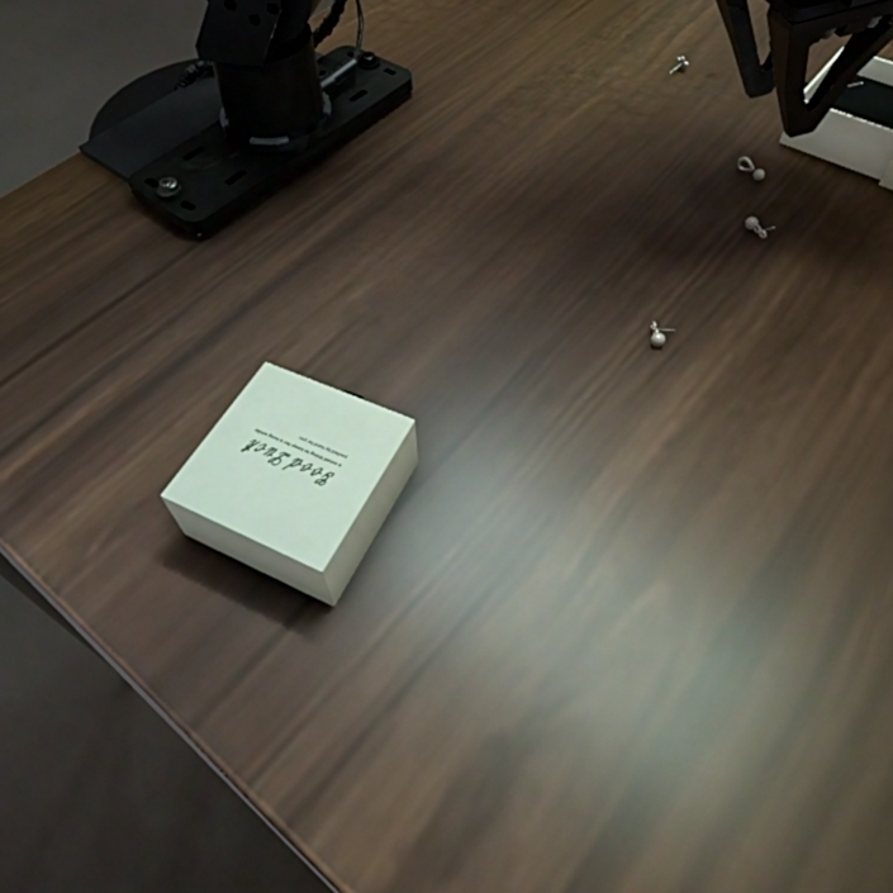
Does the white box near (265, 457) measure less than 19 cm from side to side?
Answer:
yes
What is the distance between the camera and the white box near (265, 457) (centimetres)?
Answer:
31.6 cm
